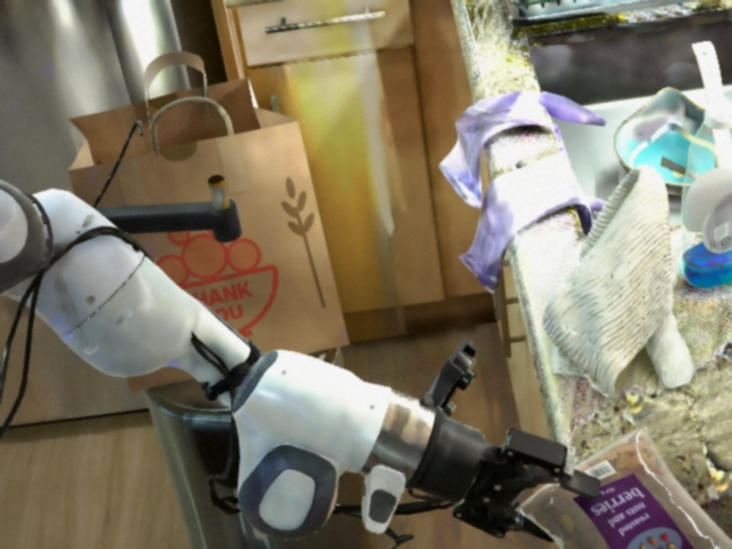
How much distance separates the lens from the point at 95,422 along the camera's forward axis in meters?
2.98

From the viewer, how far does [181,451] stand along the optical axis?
2.06 metres

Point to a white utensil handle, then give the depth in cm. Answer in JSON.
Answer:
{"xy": [708, 52], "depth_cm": 207.6}

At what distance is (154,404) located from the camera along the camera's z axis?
2.04 meters

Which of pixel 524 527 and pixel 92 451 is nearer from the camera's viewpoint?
pixel 524 527

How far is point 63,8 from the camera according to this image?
2386 mm

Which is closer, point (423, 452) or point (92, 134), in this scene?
point (423, 452)

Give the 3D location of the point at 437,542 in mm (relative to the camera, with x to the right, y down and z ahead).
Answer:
(125, 471, 2620)

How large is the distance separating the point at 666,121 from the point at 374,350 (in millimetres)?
1019

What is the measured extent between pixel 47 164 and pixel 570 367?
4.050 feet

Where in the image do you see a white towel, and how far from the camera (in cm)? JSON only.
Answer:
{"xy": [583, 325], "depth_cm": 160.0}

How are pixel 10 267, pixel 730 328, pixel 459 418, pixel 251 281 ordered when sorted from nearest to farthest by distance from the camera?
1. pixel 10 267
2. pixel 730 328
3. pixel 251 281
4. pixel 459 418

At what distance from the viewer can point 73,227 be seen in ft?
4.36

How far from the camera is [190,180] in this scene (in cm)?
185.6

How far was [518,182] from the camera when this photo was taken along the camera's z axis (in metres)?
1.93

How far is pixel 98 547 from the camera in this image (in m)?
2.72

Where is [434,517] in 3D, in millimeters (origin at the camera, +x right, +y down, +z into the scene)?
(122, 434, 2668)

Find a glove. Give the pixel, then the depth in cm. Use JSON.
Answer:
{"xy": [463, 161], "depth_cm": 225.7}

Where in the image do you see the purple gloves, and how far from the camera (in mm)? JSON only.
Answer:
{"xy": [533, 187], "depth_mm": 1921}

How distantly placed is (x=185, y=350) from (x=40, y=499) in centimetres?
152.0

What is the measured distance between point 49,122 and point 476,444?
1343 millimetres
